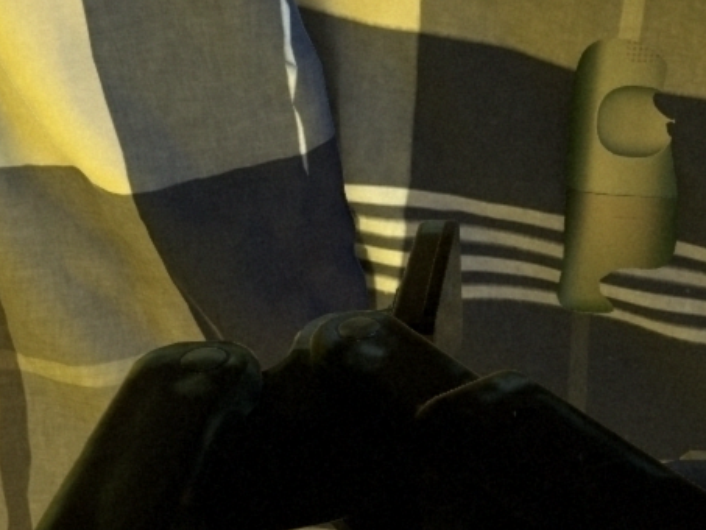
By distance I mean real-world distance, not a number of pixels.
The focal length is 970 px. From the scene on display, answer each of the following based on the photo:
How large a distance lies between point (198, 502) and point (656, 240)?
0.969ft

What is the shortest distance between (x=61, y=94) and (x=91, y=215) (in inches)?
2.02

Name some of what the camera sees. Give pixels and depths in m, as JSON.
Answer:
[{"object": "green remote", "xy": [633, 189], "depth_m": 0.351}]

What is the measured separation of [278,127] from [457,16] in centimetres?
7.5

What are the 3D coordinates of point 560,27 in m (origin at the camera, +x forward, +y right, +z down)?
(0.336, 0.073, -0.085)

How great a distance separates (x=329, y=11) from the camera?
0.36m

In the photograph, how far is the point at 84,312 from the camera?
1.164ft

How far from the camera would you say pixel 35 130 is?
1.089 ft

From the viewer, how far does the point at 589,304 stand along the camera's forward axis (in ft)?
1.24

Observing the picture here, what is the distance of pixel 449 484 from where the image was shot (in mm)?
95

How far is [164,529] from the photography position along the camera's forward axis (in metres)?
0.09

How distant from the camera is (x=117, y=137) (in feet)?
1.05

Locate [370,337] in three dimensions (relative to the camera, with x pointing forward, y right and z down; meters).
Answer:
(0.114, 0.002, 0.008)

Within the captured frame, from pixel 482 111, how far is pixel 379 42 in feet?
0.15

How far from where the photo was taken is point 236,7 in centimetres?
31.3
